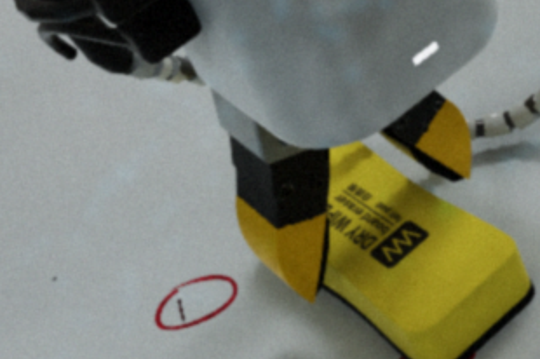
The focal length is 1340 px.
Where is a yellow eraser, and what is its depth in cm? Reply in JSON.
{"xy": [403, 291], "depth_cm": 45.5}
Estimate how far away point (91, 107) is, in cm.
64.0
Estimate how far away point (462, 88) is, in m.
0.565
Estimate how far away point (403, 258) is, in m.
0.466
